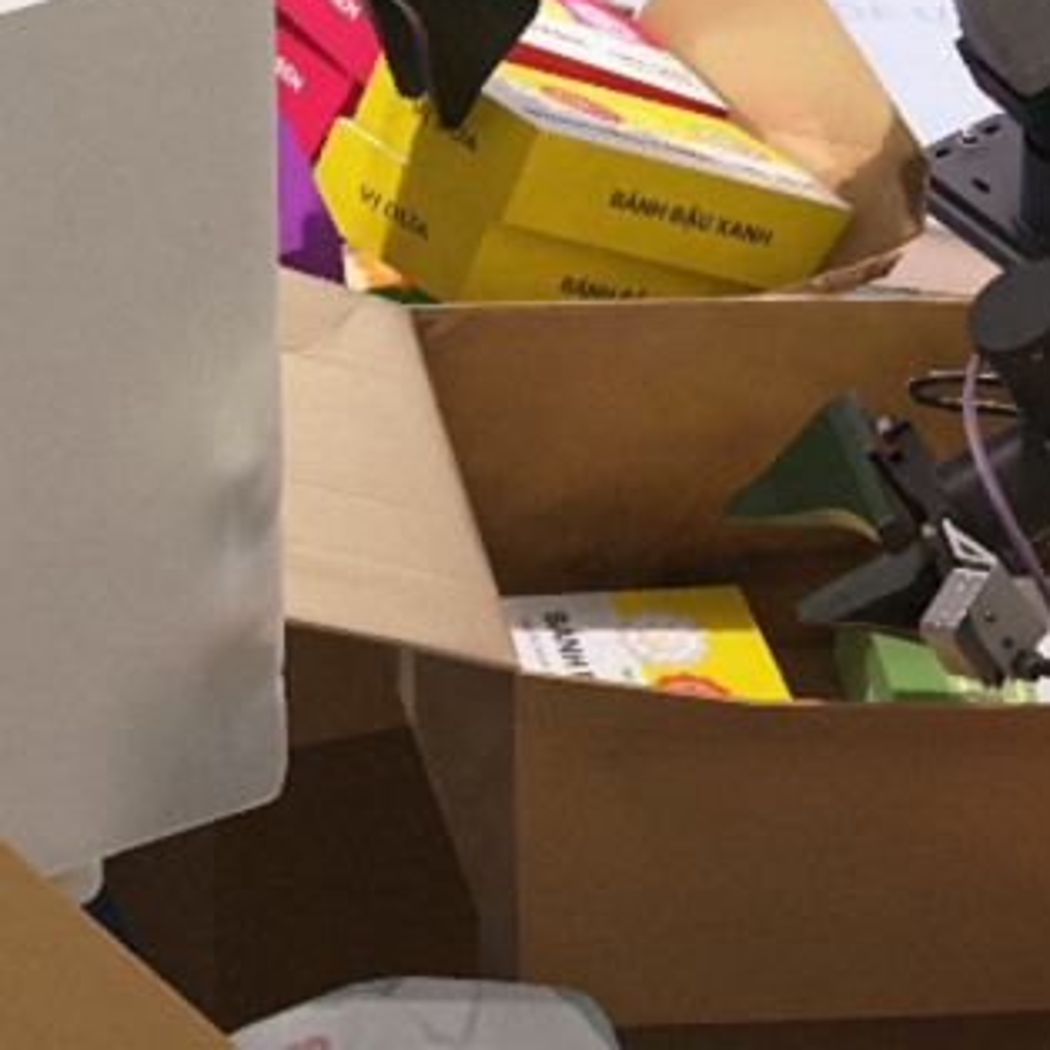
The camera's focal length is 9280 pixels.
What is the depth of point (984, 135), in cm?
505.3
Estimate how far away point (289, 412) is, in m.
4.430
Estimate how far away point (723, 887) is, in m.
4.464
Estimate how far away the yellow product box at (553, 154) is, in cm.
474.3
